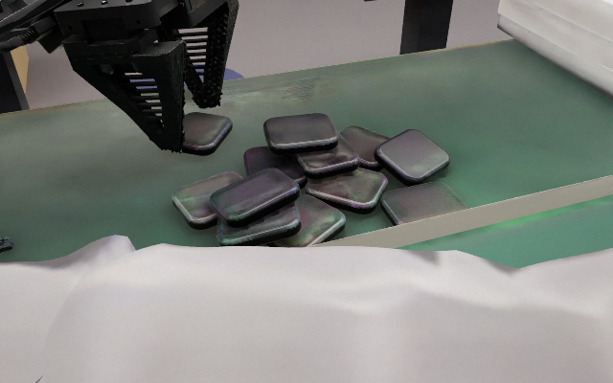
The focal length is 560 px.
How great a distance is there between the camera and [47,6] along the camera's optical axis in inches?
10.36

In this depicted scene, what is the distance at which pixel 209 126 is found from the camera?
39.9 centimetres

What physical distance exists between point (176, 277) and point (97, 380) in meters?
0.037

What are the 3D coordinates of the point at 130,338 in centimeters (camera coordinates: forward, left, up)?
(15.5, 4.9, -4.1)

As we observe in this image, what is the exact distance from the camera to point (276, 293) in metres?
0.172

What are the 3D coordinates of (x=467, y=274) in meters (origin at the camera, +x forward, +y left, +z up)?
(0.183, -0.052, -0.027)

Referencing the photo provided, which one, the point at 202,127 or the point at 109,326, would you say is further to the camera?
the point at 202,127

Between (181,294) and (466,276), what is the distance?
0.090 m

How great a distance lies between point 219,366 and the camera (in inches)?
6.15

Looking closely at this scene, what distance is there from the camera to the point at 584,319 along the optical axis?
17.0 cm

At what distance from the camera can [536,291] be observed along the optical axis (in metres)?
0.178

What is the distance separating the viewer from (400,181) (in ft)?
1.154

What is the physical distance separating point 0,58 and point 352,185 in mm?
403

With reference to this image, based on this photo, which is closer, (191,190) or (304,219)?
(304,219)

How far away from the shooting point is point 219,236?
0.297 meters

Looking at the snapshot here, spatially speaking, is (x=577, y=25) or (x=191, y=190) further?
(x=577, y=25)
